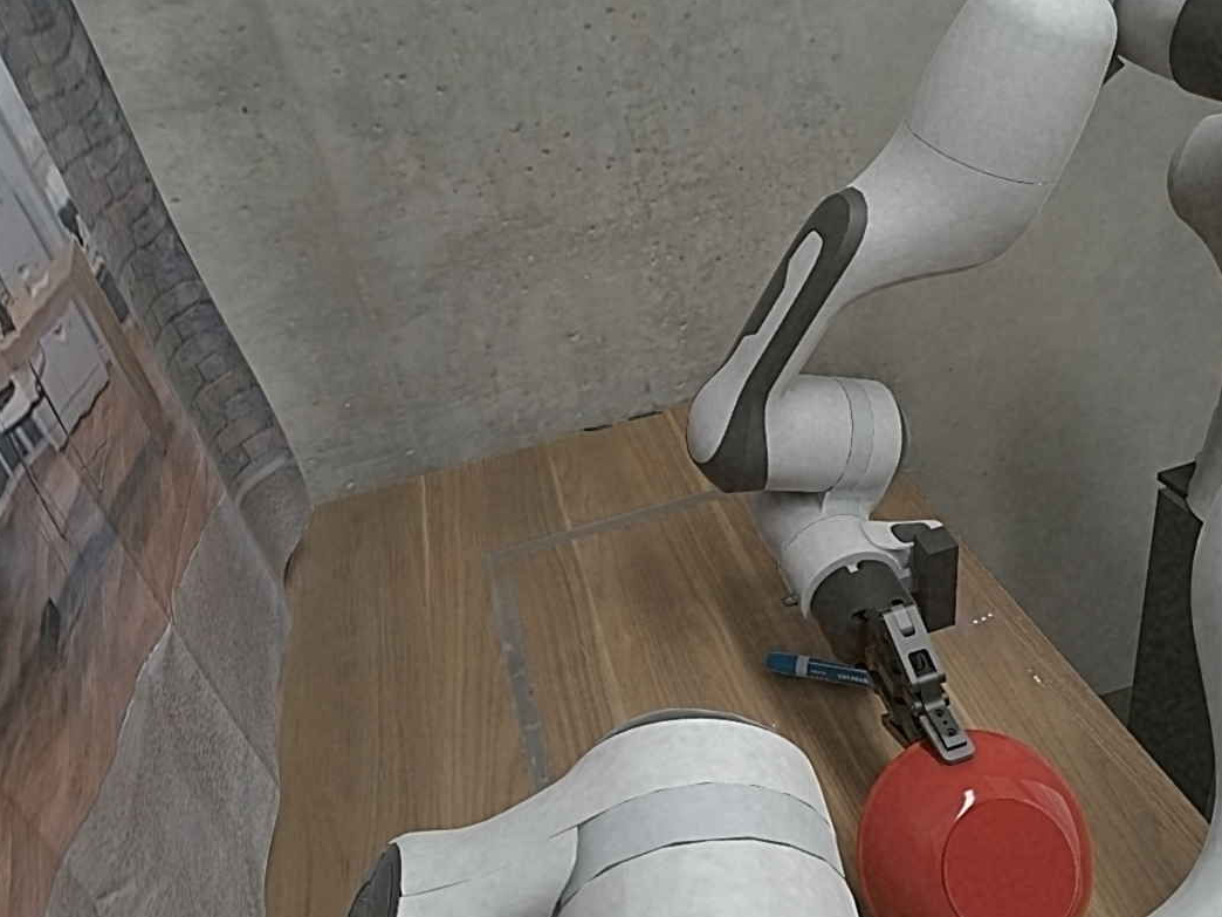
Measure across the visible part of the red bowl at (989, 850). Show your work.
Physical size ≈ 15.0 cm
Edge pixels: (860, 883), (1089, 836)
Size in pixels = sqrt((1089 - 860)^2 + (883 - 836)^2) = 234 px
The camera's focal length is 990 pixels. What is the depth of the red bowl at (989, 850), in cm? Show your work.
Distance = focal length * physical size / size in pixels = 990 * 15.0 / 234 = 63.5 cm
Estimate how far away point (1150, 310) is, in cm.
148.3
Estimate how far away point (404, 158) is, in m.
1.140
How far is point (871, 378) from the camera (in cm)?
143.4
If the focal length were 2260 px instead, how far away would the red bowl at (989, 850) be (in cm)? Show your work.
Distance = focal length * physical size / size in pixels = 2260 * 15.0 / 234 = 144.9 cm
